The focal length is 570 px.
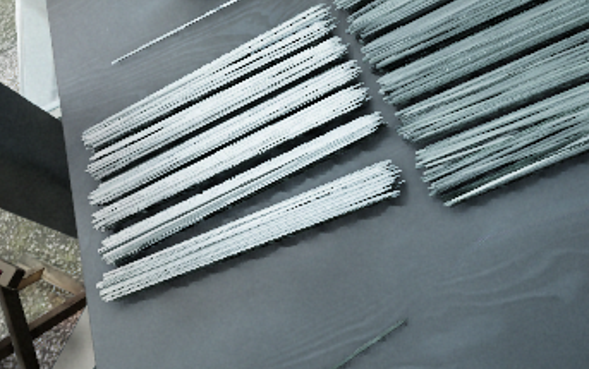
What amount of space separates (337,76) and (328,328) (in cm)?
26.1

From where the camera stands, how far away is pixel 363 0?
0.646 meters

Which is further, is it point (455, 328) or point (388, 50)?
point (388, 50)

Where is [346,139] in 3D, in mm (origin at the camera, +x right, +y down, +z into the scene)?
(53, -46, 579)

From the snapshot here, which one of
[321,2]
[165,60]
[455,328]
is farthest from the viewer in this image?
[165,60]

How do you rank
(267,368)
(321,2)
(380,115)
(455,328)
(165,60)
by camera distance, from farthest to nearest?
(165,60) > (321,2) > (380,115) > (267,368) > (455,328)

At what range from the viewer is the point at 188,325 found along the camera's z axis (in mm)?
585

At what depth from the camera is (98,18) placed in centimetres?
79.5

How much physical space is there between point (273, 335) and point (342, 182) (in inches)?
6.30

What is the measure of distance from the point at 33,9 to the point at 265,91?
3.751 ft

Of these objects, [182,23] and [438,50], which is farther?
[182,23]

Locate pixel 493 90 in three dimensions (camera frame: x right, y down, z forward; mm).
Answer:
(194, -92, 544)

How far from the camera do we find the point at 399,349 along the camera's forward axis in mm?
509

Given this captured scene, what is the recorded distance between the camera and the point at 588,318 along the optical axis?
18.37 inches

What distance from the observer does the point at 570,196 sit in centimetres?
50.3

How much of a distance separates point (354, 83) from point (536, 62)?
18.5cm

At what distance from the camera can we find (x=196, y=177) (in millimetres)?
625

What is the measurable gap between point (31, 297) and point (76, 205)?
2.323 feet

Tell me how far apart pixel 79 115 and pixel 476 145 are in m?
0.495

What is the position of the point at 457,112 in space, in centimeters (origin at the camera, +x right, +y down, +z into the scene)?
(16.0, -7.1, 55.0)

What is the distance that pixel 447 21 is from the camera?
58.8cm

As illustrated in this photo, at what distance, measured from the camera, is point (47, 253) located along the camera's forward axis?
4.301 feet

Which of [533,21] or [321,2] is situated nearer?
[533,21]
